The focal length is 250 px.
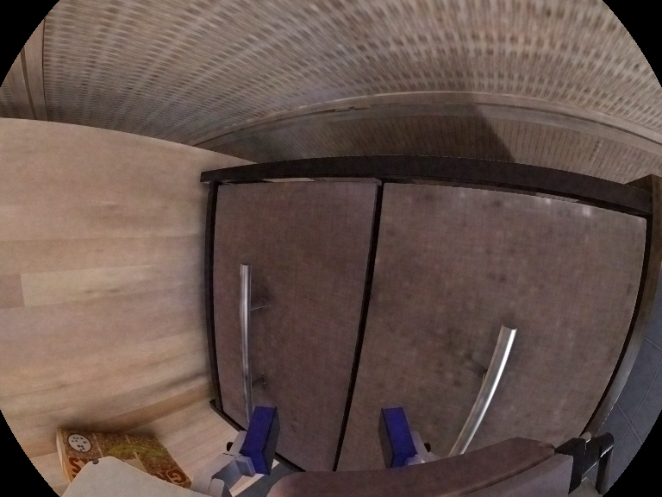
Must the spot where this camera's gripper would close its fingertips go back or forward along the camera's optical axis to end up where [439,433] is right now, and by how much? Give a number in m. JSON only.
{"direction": "forward", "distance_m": 0.030}

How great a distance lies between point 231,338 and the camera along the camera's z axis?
0.932 ft

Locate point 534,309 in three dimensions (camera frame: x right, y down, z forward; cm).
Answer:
(12.4, 3.7, 11.7)

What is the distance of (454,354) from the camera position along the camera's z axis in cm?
14.6

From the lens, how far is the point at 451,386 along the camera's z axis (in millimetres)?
146

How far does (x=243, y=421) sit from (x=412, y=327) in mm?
299

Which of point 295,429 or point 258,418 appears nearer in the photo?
point 258,418

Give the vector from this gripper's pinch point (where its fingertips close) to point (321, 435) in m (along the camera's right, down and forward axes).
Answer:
(-0.009, 0.103, 0.100)

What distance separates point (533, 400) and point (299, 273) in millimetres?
213

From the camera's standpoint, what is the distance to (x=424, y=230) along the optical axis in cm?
15.9

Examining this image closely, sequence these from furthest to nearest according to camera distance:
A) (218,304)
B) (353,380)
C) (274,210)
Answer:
(353,380), (218,304), (274,210)

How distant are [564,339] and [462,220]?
0.105m

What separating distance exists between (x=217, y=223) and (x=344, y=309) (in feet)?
0.621

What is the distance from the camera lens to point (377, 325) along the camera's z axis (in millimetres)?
178

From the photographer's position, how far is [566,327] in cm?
10.3

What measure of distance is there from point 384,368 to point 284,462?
0.235 meters

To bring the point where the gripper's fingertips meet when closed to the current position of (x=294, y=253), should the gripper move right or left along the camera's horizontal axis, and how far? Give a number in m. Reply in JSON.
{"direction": "left", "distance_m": 0.031}

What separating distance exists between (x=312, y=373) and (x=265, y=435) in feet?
0.419

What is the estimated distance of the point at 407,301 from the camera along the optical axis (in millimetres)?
166

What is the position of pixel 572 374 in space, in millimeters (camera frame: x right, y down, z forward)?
(156, 81, 96)

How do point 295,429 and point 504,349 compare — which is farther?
point 295,429

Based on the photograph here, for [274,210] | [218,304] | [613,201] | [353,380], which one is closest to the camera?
[613,201]

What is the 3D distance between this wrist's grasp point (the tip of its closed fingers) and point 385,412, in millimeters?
32

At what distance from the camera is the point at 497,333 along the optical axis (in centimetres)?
13.0

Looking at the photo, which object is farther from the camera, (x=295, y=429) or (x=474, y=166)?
(x=295, y=429)

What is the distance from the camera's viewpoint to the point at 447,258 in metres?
0.150

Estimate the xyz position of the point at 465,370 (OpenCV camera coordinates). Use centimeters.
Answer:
(9.1, 8.2, 14.1)
